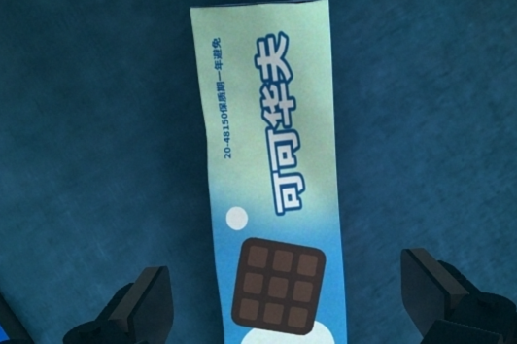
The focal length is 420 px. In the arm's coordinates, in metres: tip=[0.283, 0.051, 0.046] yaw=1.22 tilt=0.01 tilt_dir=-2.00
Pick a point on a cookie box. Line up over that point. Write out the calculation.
Cookie box: pixel (248, 112)
Going straight down, the gripper lands at: (283, 250)
Error right in the picture ≈ -0.010 m
Error up in the picture ≈ 0.059 m
Picture right, in the arm's axes = (cos(yaw), sin(yaw)) = (cos(1.22), sin(1.22)) = (0.344, 0.939)
Picture up, in the arm's axes = (-sin(yaw), cos(yaw)) = (-0.939, 0.344)
Move = error right × picture right + error up × picture up = -0.010 × (0.344, 0.939) + 0.059 × (-0.939, 0.344) = (-0.059, 0.011) m
Target = tip + move = (0.283, 0.051) + (-0.059, 0.011) = (0.224, 0.062) m
Distance to move = √((-0.059)² + 0.011²) = 0.060 m
Lined up already (within 0.02 m)? 0.060 ≥ 0.02, so no
